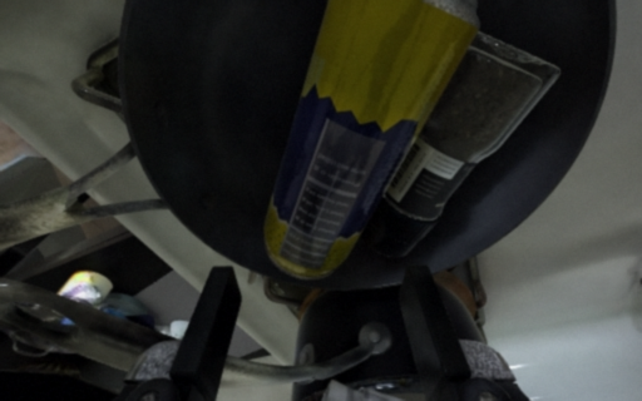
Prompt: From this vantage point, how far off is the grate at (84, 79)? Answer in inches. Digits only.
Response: 6.6

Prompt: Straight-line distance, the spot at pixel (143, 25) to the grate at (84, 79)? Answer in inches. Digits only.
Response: 3.8

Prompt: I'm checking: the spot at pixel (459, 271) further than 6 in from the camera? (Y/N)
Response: Y

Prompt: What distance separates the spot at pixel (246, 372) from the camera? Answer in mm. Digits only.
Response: 114

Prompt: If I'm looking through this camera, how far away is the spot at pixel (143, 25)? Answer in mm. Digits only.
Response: 106

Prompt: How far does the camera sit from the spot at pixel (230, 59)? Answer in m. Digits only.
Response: 0.145

